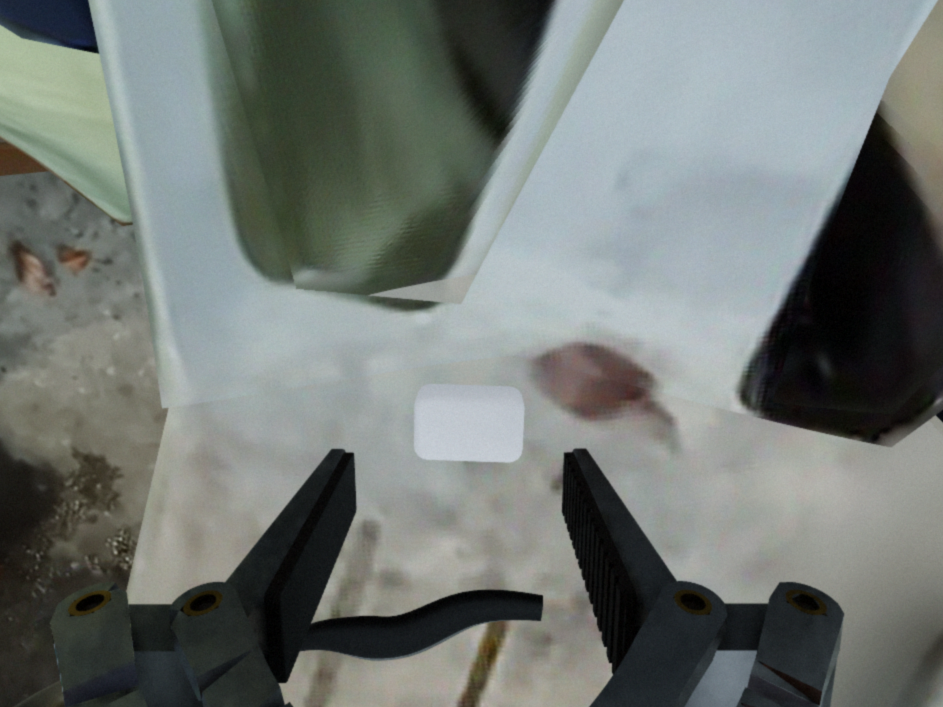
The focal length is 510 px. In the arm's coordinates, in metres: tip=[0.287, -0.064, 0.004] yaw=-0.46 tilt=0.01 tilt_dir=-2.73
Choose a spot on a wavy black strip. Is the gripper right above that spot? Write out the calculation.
Wavy black strip: at (379, 630)
Going straight down, the gripper lands at: (461, 447)
Gap right in the image ≈ -0.034 m
Gap up in the image ≈ -0.086 m
Image right, in the arm's axes = (cos(yaw), sin(yaw)) = (cos(-0.46), sin(-0.46)) = (0.896, -0.444)
Image up, in the arm's axes = (-sin(yaw), cos(yaw)) = (0.444, 0.896)
Move = gap right × image right + gap up × image up = -0.034 × (0.896, -0.444) + (-0.086) × (0.444, 0.896) = (-0.069, -0.062) m
Target = tip + move = (0.287, -0.064) + (-0.069, -0.062) = (0.218, -0.126) m
Length of the move = √((-0.069)² + (-0.062)²) = 0.093 m
Lined up (within 0.02 m)? 0.093 ≥ 0.02, so no
